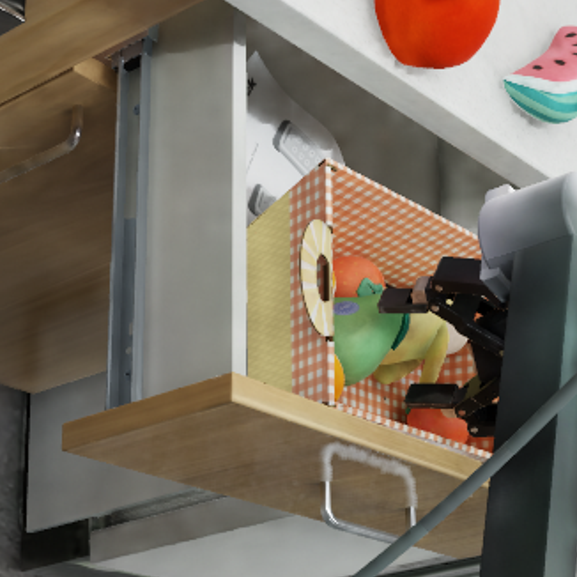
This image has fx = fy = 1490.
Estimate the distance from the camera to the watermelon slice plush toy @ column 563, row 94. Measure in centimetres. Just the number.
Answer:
115
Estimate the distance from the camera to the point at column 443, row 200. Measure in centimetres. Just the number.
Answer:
135
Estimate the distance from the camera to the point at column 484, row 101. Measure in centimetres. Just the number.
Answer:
113
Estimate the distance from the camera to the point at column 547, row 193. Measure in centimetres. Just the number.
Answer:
49
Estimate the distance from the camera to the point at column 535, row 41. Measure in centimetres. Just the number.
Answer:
122
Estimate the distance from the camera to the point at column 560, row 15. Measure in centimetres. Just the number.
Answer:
127
